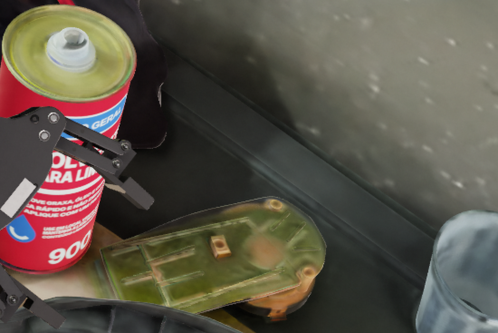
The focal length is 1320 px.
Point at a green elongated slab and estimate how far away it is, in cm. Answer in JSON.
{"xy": [203, 261], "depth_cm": 96.1}
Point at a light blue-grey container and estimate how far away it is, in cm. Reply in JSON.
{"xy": [491, 268], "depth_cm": 101.3}
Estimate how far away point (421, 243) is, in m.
1.067
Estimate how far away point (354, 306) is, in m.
1.022
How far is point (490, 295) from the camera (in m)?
1.027
